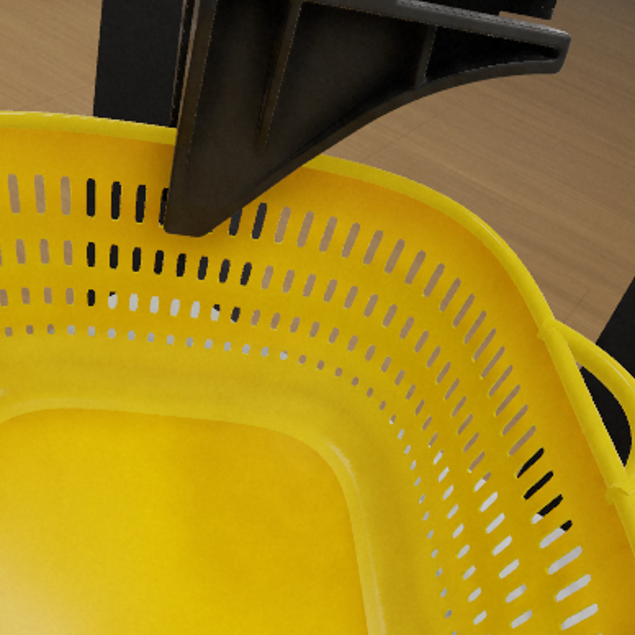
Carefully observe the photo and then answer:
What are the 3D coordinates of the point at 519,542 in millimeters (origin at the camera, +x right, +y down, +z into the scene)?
(51, 57, 228)

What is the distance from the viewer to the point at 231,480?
0.282 meters

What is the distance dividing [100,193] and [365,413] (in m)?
0.113

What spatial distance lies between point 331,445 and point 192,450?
48 mm

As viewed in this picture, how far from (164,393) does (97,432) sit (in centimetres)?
2.8

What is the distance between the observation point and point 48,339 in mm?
290

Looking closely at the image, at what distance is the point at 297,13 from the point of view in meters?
0.230

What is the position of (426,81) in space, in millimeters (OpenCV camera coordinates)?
(30, -65, 248)

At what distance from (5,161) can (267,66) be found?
0.083m

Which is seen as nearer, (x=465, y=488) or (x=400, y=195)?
(x=465, y=488)

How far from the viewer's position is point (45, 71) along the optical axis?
210.6 cm

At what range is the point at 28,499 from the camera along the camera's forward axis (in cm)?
25.8

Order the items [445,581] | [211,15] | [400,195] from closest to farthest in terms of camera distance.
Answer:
[211,15]
[445,581]
[400,195]

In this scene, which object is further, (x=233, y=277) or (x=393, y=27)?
(x=233, y=277)

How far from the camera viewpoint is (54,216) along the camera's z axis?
27.5 centimetres

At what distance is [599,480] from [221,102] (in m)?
0.142

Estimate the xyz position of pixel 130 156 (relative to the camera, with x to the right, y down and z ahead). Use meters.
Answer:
(-0.057, -0.049, 0.273)

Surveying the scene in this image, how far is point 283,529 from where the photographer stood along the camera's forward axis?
27.2 centimetres

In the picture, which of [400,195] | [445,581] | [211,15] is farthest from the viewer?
[400,195]

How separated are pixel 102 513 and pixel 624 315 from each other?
0.480 meters

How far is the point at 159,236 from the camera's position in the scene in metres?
0.285

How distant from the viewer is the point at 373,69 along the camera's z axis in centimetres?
25.5

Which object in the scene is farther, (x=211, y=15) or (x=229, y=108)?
(x=229, y=108)
